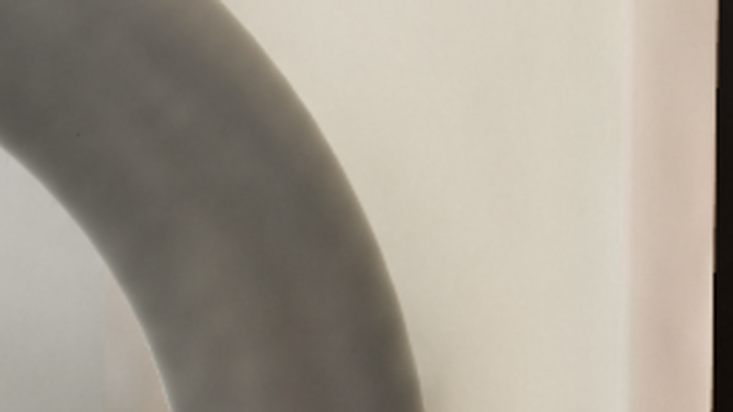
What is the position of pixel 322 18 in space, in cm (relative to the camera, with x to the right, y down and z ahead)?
(-0.4, -1.6, 34.9)

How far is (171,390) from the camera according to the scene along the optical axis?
0.312 meters

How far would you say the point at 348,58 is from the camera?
347mm

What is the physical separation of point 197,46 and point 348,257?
0.81 inches

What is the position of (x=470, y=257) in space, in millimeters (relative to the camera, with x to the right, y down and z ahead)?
(9, 4, 336)

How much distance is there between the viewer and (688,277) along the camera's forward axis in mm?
326

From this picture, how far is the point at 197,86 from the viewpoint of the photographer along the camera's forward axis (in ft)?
0.982

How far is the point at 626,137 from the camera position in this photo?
32.0 cm

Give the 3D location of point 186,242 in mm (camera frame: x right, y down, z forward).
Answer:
(-14, 3, 302)

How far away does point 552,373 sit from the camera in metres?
0.329

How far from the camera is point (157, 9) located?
0.979ft

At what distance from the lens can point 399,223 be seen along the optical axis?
0.343m

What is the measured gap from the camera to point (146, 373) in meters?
0.374
